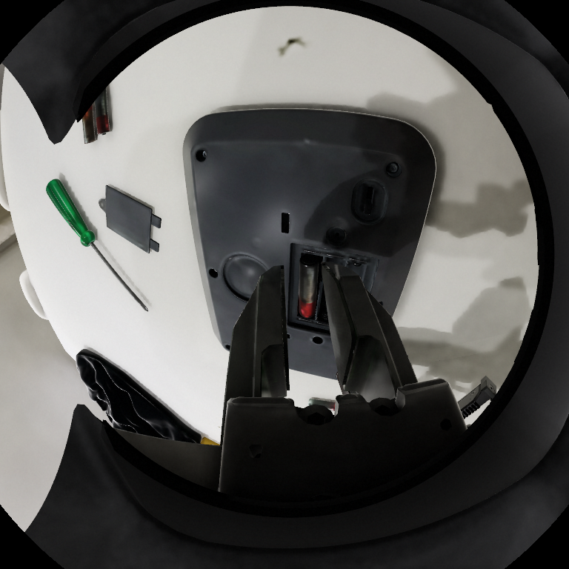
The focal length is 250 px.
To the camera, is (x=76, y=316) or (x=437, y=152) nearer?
(x=437, y=152)

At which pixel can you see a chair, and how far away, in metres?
[27,289], 0.440 metres

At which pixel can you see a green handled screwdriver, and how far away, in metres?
[70, 215], 0.184 metres

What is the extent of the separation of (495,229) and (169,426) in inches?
25.73

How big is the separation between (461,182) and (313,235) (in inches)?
3.32

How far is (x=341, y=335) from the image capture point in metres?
0.072

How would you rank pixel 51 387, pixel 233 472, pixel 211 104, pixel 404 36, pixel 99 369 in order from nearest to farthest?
pixel 233 472 < pixel 404 36 < pixel 211 104 < pixel 99 369 < pixel 51 387

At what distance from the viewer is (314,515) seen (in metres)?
0.011

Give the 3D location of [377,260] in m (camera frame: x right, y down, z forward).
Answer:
(0.047, -0.012, 0.118)

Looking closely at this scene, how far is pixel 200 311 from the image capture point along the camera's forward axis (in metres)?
0.217

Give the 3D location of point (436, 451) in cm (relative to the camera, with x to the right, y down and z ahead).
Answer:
(2.0, 2.2, 2.3)

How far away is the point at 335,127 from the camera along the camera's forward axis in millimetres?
90

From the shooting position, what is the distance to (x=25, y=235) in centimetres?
29.8

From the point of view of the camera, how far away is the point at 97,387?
445 millimetres

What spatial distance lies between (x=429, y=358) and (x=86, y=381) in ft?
2.196

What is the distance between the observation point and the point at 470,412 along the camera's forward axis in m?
0.110

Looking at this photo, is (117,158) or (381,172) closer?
(381,172)

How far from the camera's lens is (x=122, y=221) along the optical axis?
0.180 meters

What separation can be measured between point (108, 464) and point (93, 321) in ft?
1.563

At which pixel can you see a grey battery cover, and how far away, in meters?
(132, 230), 0.181 meters
